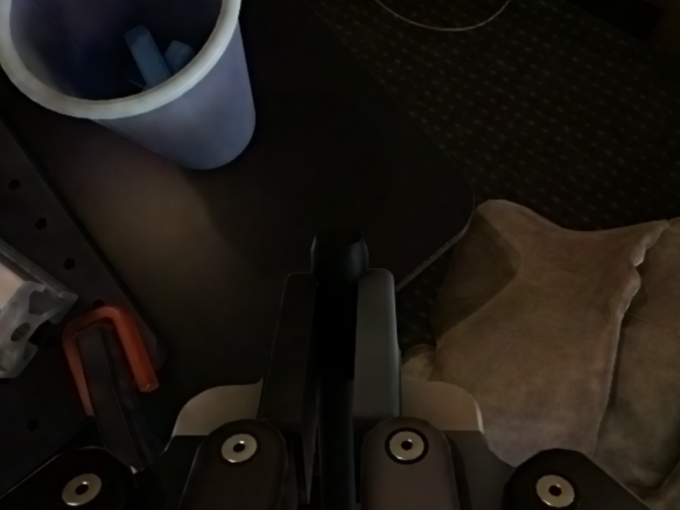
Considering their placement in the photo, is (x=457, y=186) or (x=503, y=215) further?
(x=503, y=215)

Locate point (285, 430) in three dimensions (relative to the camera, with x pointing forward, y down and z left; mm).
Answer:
(93, 25, 8)

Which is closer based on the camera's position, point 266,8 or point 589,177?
point 266,8

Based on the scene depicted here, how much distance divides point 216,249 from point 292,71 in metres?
0.100

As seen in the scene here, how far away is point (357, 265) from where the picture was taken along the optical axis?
0.116 m

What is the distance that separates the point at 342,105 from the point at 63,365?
17.9 centimetres

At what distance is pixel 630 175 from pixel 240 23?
2.802 ft

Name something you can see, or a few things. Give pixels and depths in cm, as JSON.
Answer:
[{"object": "cup", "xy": [47, 50], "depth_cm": 24.5}]

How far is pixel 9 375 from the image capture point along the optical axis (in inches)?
11.29

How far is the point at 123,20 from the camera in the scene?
277mm

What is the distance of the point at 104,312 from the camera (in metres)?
0.286

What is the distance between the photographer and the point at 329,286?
0.383 ft

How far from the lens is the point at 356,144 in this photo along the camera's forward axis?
31.5cm

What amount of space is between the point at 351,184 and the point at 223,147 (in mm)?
64

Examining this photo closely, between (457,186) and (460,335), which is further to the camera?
(460,335)

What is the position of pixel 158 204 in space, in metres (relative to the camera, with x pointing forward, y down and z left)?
(0.319, -0.025, 0.090)

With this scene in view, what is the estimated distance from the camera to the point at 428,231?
0.989ft

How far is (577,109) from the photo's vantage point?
3.411 feet
